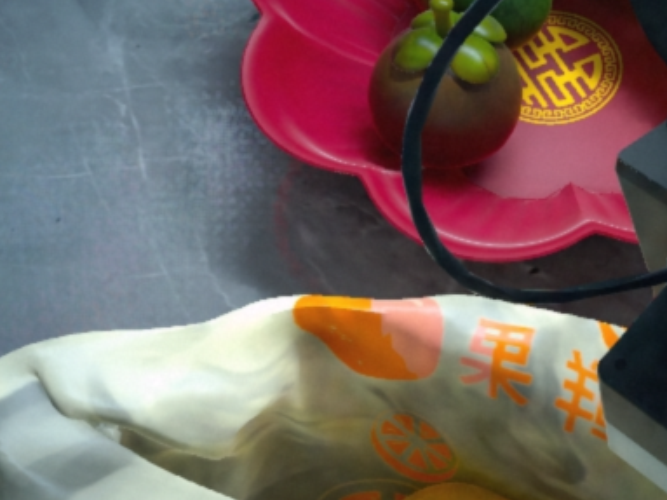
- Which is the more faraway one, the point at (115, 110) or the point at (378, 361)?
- the point at (115, 110)
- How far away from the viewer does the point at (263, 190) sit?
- approximately 64.3 cm
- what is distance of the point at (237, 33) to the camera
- approximately 68.9 cm
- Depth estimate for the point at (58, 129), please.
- approximately 67.0 cm
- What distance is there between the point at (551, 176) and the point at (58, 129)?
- approximately 20.5 cm
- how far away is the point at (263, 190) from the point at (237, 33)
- approximately 8.4 cm
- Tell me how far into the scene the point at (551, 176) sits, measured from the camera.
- approximately 63.0 cm
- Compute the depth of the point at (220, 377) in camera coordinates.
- approximately 49.6 cm
